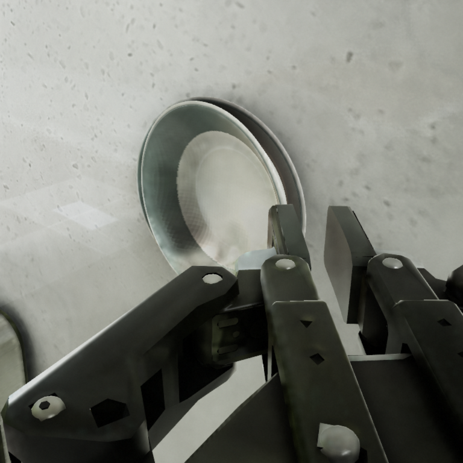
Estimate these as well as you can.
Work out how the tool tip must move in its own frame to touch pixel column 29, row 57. To get to pixel column 29, row 57: 13.5 centimeters to the left, 3.6 centimeters up and 16.0 centimeters forward.
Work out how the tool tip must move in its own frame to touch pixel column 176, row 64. To get to pixel column 176, row 64: 4.7 centimeters to the left, 4.1 centimeters up and 9.3 centimeters forward.
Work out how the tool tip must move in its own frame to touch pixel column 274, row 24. To get to pixel column 274, row 24: 0.6 centimeters to the left, 6.0 centimeters up and 6.3 centimeters forward.
